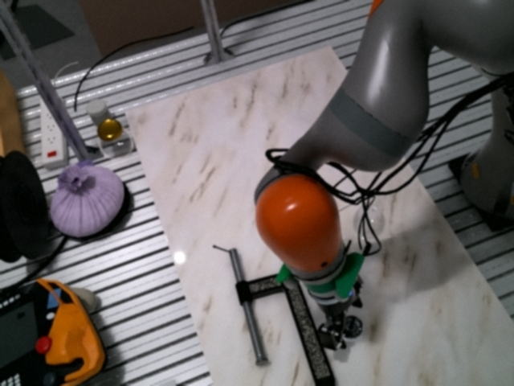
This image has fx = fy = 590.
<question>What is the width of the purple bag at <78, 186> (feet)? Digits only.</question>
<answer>0.5</answer>
